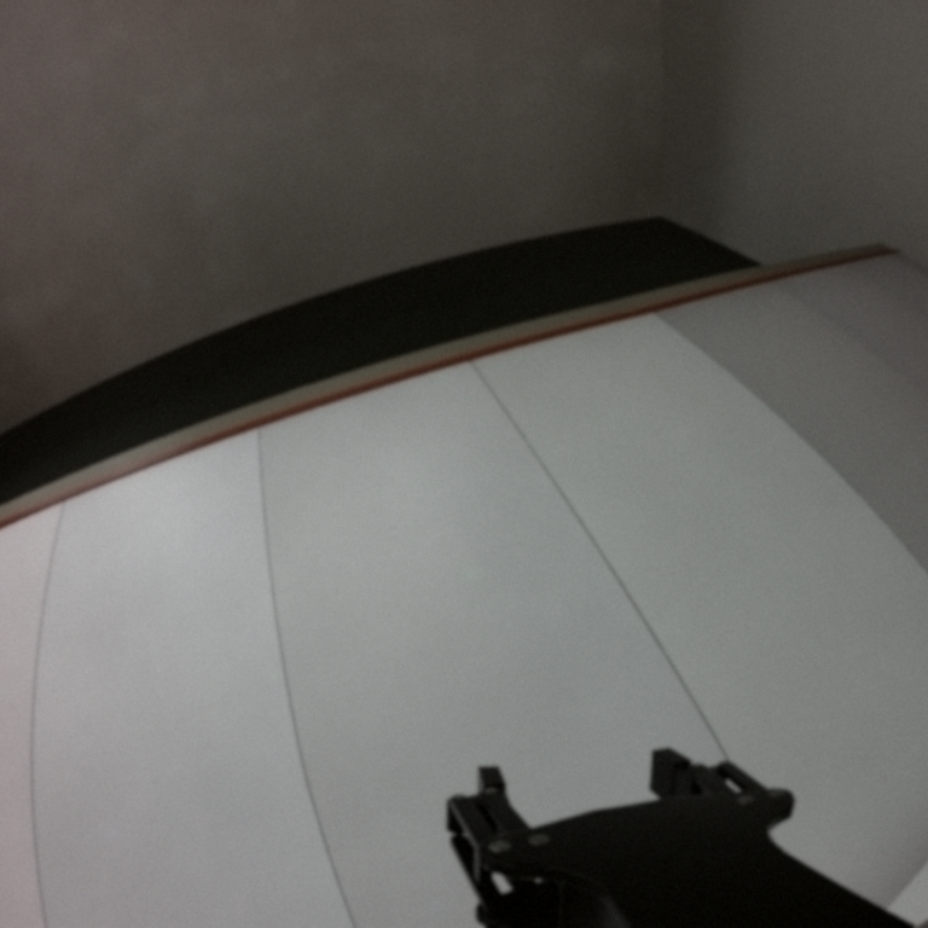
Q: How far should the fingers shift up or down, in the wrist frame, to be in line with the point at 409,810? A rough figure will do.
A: Measured in the wrist cam image, the point at 409,810's vertical distance from the end effector's aim line is 13 cm down.
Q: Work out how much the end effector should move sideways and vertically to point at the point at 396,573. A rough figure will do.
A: For a straight-on approach to the point at 396,573, shift the end effector 9 cm left and 10 cm up.
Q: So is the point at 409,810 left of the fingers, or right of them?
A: Relative to my fingers, the point at 409,810 is on my left.
